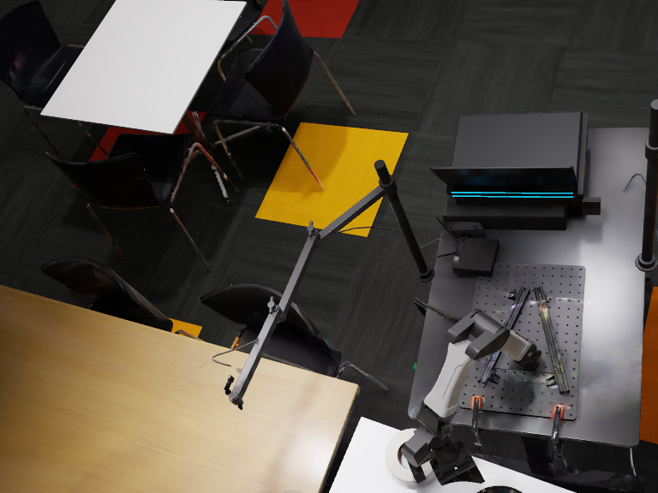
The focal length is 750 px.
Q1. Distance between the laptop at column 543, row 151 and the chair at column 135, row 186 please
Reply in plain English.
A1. It comes to 173 cm.

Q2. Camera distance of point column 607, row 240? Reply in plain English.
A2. 216 cm.

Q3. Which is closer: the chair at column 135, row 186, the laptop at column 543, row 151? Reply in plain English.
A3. I'd say the laptop.

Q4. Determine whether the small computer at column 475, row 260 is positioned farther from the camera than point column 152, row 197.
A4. nope

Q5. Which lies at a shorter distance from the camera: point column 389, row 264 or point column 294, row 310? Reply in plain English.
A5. Going with point column 294, row 310.

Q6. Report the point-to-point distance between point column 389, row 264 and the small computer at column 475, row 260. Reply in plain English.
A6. Approximately 111 cm.

